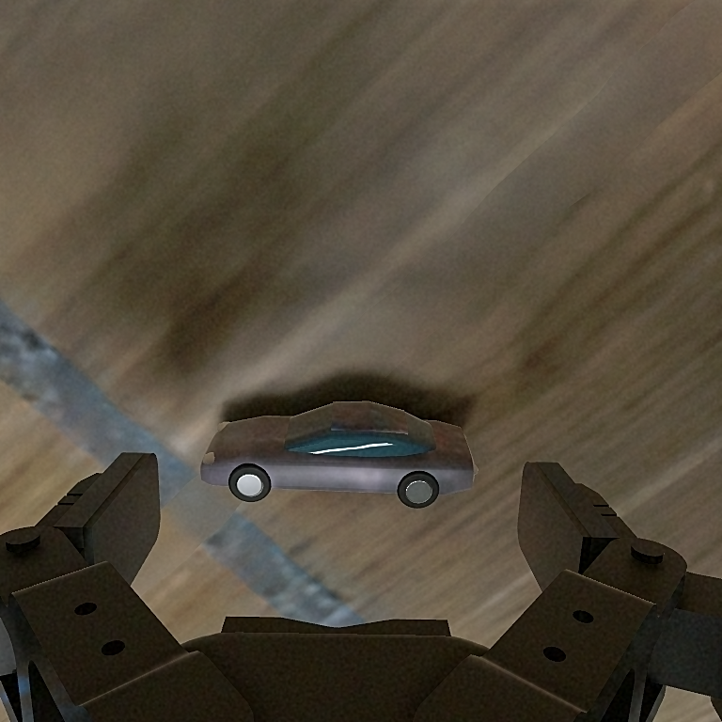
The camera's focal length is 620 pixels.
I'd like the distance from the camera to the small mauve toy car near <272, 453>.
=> approximately 6.2 inches
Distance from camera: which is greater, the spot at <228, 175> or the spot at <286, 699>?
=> the spot at <228, 175>
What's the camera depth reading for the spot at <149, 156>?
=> approximately 6.2 inches
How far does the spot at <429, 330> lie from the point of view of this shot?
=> approximately 6.9 inches
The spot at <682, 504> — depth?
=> approximately 7.7 inches
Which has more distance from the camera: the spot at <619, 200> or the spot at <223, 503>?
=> the spot at <223, 503>
